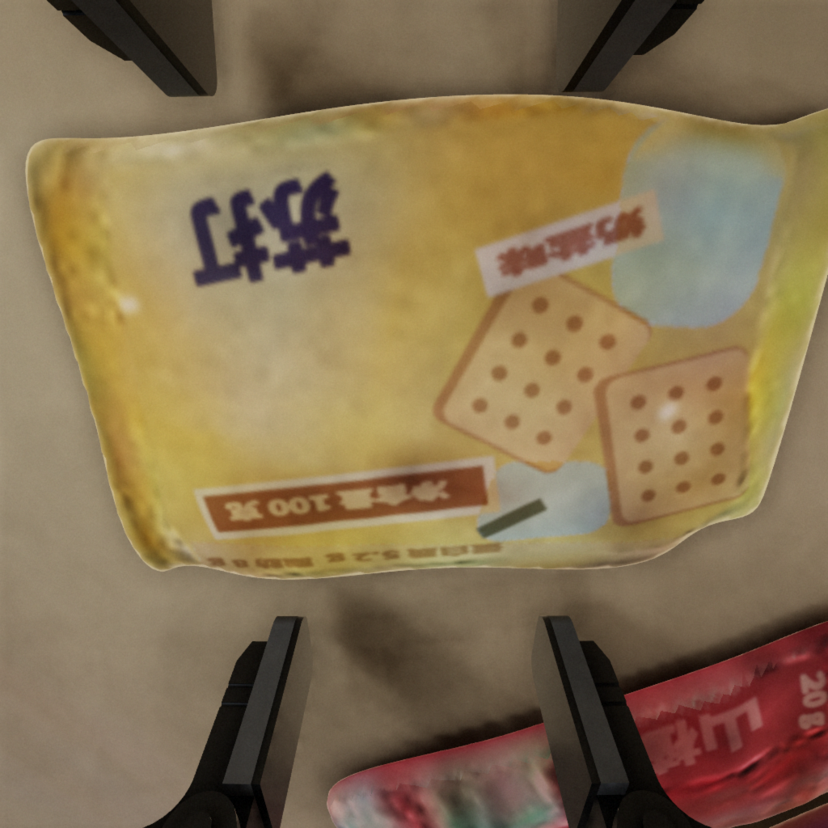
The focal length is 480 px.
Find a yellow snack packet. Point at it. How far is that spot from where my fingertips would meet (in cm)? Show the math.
Where the fingertips would meet: at (422, 647), depth ≈ 12.0 cm
Yellow snack packet: at (199, 298), depth ≈ 8.5 cm
Forward = object depth - fingertip depth = 8.5 - 12.0 = -3.5 cm
Right of the fingertips ≈ -4.0 cm
Down from the fingertips ≈ -7.8 cm
Distance = √(forward² + right² + down²) = √((-3.5)² + (-4.0)² + (-7.8)²) = 9.4 cm
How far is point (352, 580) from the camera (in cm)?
13.3
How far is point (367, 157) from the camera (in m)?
0.08
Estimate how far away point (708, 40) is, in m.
0.09
